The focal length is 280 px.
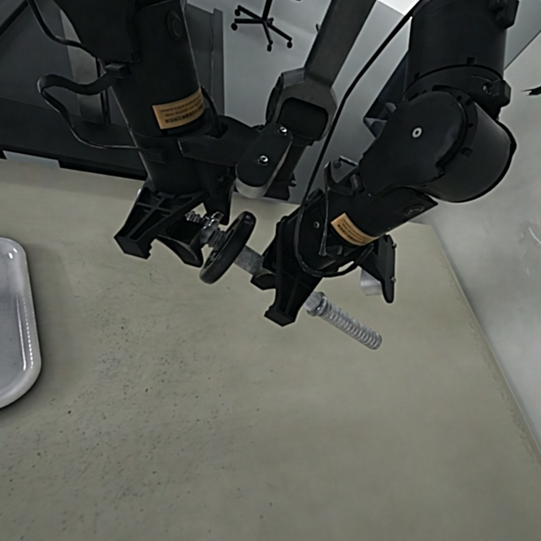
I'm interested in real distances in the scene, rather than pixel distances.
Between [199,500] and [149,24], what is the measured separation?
415mm

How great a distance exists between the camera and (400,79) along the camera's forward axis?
1538mm

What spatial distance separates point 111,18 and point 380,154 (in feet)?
0.539

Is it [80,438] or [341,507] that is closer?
[80,438]

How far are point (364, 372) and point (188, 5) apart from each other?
44.44 inches

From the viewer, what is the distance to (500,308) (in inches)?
21.84

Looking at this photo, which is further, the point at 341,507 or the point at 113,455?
the point at 341,507

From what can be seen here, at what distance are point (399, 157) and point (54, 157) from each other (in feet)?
1.593

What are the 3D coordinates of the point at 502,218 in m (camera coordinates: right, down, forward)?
(0.498, -0.111, 0.549)

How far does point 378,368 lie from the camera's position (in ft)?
1.542

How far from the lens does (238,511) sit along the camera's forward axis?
13.31 inches

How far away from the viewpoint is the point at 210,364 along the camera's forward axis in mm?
395

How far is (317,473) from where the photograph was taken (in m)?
0.376

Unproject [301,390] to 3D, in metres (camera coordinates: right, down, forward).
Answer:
(0.048, 0.165, 0.416)

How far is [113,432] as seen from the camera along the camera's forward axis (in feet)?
1.107

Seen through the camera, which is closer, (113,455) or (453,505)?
(113,455)

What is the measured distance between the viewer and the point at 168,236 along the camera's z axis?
0.246 metres
